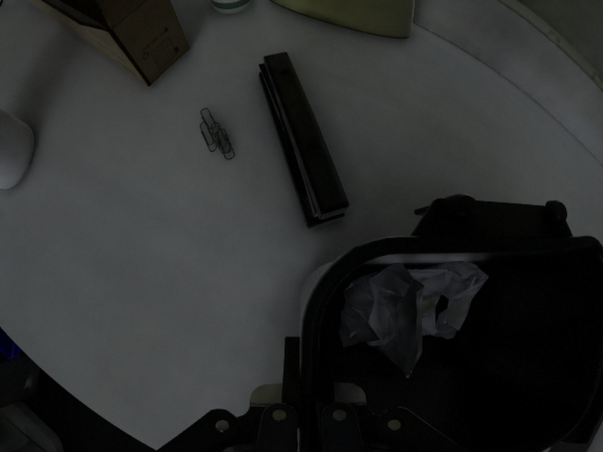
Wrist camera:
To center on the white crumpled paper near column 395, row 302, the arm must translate right.
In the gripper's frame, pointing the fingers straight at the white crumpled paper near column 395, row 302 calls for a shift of 72mm right and 37mm down.
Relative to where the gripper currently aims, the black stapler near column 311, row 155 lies 5mm right and 71mm up.
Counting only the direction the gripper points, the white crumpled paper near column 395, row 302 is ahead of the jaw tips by 86mm.
